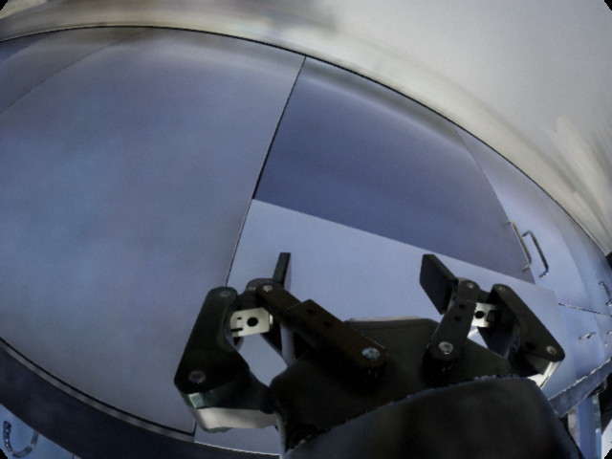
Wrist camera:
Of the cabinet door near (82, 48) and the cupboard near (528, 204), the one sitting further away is the cupboard.
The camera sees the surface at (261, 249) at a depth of one hundred seventy millimetres.
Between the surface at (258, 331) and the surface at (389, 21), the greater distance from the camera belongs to the surface at (389, 21).
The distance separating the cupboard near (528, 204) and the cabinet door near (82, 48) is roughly one thousand three hundred millimetres.
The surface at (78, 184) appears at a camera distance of one hundred seventy-nine millimetres.
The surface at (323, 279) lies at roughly one hundred seventy-one millimetres from the camera.
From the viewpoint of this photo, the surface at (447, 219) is three hundred thirty-one millimetres away.
